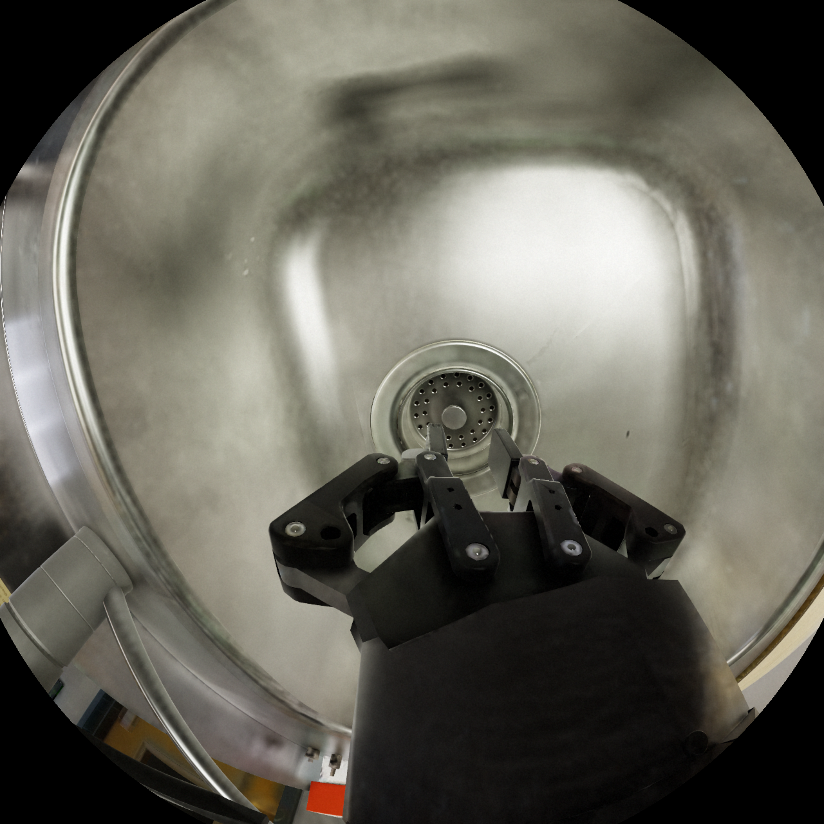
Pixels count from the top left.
Query: Is the gripper currently to the right of the point at (331, 325), so that it must move left?
Result: yes
Query: quick check: the point at (671, 498) left or right of the tool tip
Result: right
Query: What's the spacing between the jaw tips and the point at (586, 359)? Measure in centimeters.
Result: about 10.3 cm
